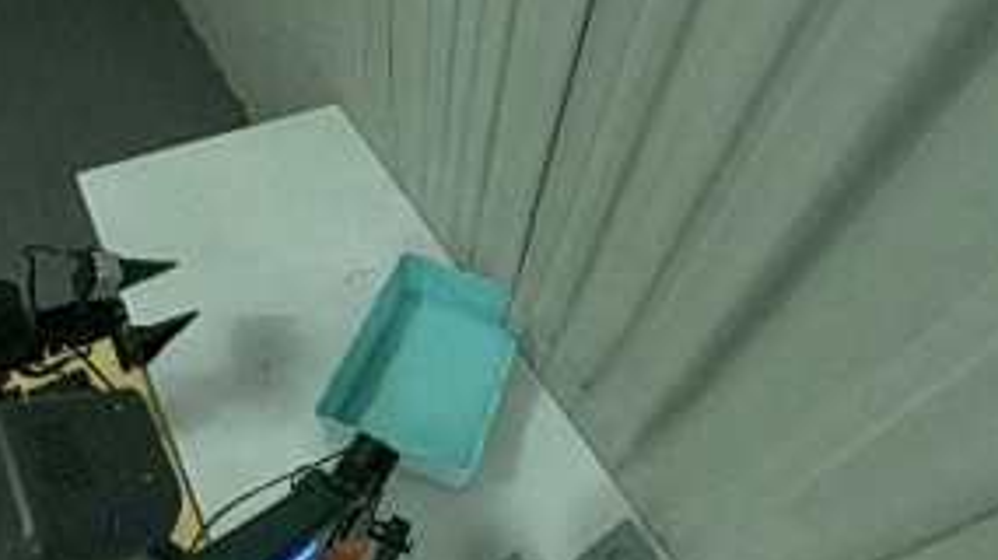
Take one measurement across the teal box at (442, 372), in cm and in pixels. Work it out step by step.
True span ≈ 26.5 cm
Edges: (352, 339), (500, 394)
Span in pixels = √((500 − 352)² + (394 − 339)²) = 158 px
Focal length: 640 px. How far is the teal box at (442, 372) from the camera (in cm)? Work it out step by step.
Distance = focal length × true span / span in pixels = 640 × 26.5 / 158 = 107.3 cm
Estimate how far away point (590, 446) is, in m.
1.047
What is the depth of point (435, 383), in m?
1.073
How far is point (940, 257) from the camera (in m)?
0.482
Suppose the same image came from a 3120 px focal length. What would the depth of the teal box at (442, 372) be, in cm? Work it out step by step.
Distance = focal length × true span / span in pixels = 3120 × 26.5 / 158 = 523.3 cm
